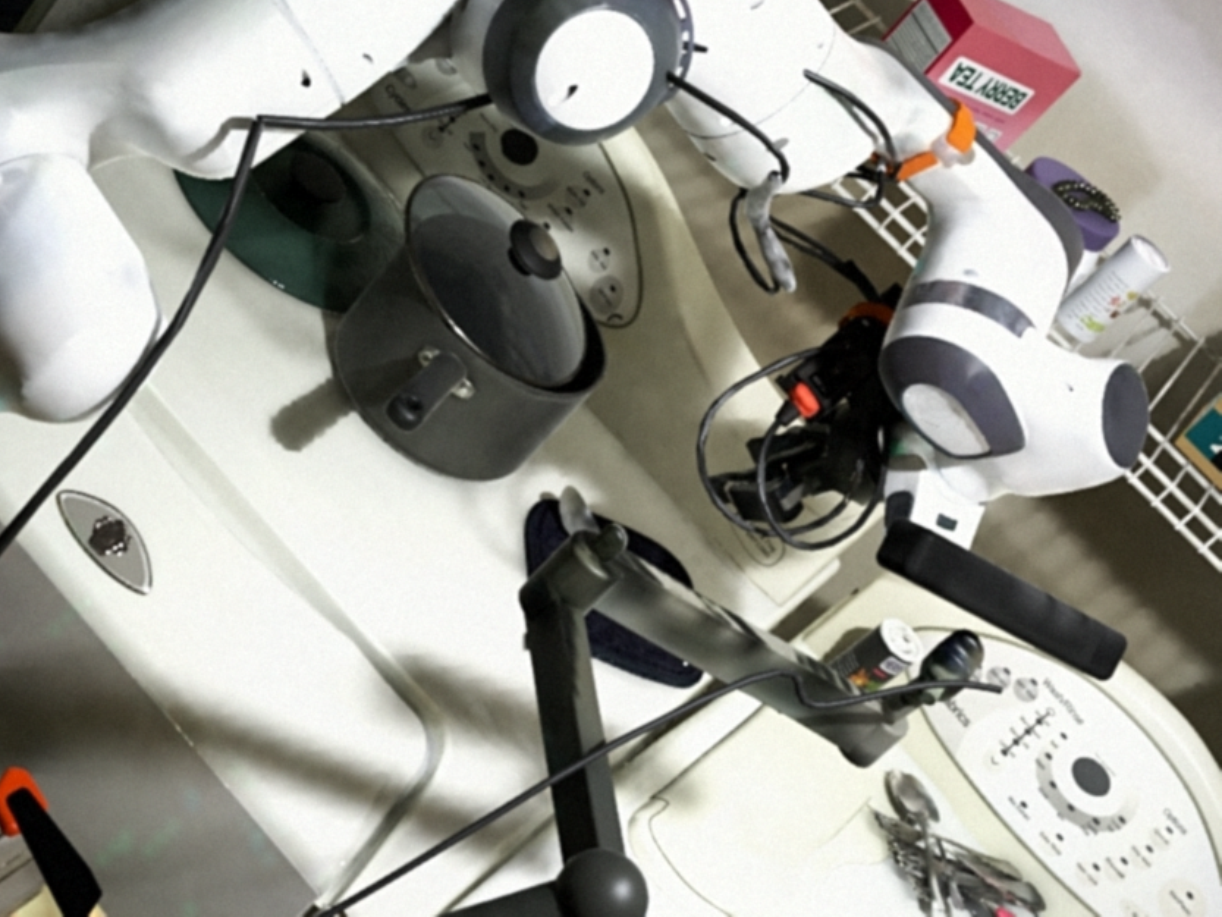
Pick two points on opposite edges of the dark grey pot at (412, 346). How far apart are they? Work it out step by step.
Physical size ≈ 18.2 cm
Edge pixels: (375, 277), (557, 428)
Size in the image = sqrt((557 - 375)^2 + (428 - 277)^2) = 236 px
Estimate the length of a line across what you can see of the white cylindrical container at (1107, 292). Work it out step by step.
Physical size ≈ 9.7 cm
Edge pixels: (1068, 330), (1157, 246)
Size in the image = sqrt((1157 - 1068)^2 + (330 - 246)^2) = 122 px
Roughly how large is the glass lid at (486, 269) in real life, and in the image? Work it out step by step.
Physical size ≈ 19.1 cm
Edge pixels: (410, 193), (582, 364)
Size in the image = sqrt((582 - 410)^2 + (364 - 193)^2) = 243 px
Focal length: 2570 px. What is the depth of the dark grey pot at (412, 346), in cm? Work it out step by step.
Distance = focal length * physical size / size in the image = 2570 * 18.2 / 236 = 198.2 cm
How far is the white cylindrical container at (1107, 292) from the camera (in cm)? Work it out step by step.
Distance = focal length * physical size / size in the image = 2570 * 9.7 / 122 = 204.3 cm
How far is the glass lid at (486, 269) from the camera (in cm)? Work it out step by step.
Distance = focal length * physical size / size in the image = 2570 * 19.1 / 243 = 202.0 cm
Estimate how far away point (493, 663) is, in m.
1.870
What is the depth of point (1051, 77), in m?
2.139
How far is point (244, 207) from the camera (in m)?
2.045
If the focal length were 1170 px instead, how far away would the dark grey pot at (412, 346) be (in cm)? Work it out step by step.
Distance = focal length * physical size / size in the image = 1170 * 18.2 / 236 = 90.2 cm
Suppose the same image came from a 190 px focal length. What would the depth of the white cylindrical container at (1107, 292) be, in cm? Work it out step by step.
Distance = focal length * physical size / size in the image = 190 * 9.7 / 122 = 15.1 cm
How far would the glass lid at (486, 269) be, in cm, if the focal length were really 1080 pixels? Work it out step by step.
Distance = focal length * physical size / size in the image = 1080 * 19.1 / 243 = 84.9 cm
